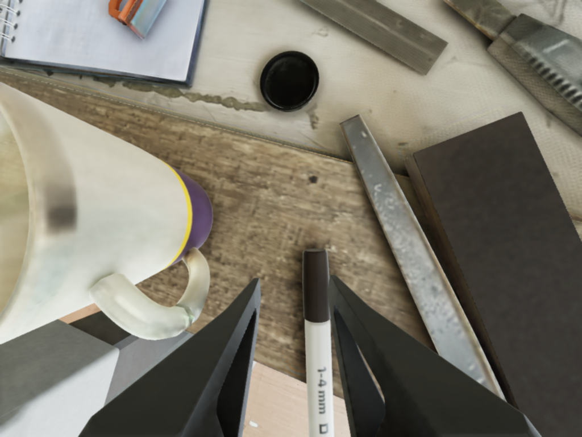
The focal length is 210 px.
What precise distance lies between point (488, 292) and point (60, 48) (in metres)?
0.381

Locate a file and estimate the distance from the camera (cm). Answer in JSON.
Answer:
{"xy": [443, 319], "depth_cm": 12.2}

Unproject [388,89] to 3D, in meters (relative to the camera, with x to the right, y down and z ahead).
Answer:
(0.072, -0.095, 0.154)

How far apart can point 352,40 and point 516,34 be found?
10.0cm

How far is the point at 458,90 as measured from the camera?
14.7 cm

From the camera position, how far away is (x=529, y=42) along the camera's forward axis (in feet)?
0.421

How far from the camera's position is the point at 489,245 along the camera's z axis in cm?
11.5

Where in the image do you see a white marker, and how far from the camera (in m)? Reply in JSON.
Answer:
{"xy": [323, 411], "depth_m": 0.127}

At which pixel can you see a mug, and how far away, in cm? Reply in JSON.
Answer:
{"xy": [105, 216], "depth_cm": 6.8}

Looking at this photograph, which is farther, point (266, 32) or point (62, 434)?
point (62, 434)

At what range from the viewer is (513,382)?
112 mm

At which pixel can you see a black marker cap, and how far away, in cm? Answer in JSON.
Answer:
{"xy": [317, 306], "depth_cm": 12.7}

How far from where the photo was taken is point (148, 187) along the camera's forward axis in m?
0.087

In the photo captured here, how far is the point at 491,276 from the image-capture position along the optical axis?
0.114 m

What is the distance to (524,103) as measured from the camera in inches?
5.53

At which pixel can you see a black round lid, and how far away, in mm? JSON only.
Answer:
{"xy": [299, 82], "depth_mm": 163}

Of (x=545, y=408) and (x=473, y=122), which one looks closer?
(x=545, y=408)

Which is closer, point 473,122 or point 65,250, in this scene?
point 65,250

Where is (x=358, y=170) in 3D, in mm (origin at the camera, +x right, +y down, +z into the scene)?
(45, -31, 138)

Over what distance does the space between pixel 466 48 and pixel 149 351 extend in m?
0.681

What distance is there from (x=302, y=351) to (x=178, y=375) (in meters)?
0.117

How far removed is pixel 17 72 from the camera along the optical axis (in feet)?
0.688
